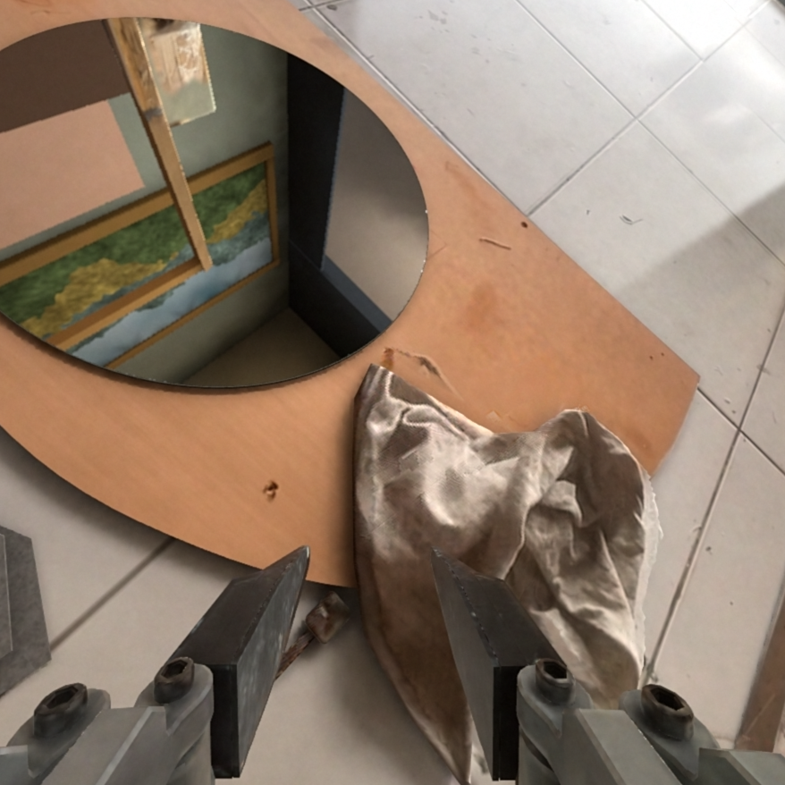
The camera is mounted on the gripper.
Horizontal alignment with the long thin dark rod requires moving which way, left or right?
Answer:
left
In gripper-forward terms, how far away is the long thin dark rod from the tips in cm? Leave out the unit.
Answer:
6
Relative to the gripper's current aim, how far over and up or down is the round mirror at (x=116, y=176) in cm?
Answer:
17 to the left; 21 up
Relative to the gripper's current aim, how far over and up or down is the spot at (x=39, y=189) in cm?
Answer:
21 to the left; 19 up
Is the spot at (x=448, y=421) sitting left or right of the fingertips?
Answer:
right
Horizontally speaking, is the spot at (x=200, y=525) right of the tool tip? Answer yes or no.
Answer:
no
